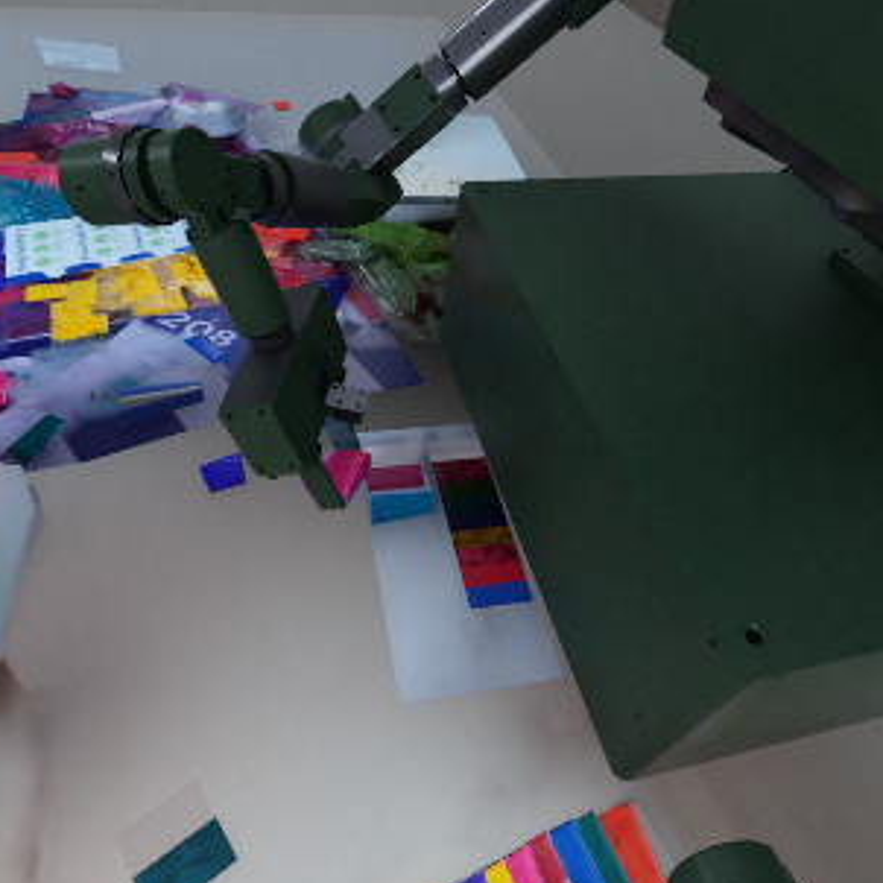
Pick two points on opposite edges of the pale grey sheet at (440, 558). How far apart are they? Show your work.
True size ≈ 14.1 cm
Opposite edges: (377, 569), (517, 546)
Apparent size = √((517 − 377)² + (569 − 546)²) = 142 px
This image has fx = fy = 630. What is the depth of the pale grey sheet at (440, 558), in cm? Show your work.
Distance = focal length × true size ÷ apparent size = 630 × 14.1 ÷ 142 = 62.6 cm
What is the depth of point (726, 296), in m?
0.524
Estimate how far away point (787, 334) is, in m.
0.495
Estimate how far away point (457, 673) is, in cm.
54.4
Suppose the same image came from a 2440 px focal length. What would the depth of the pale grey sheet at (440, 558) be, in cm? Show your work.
Distance = focal length × true size ÷ apparent size = 2440 × 14.1 ÷ 142 = 242.3 cm
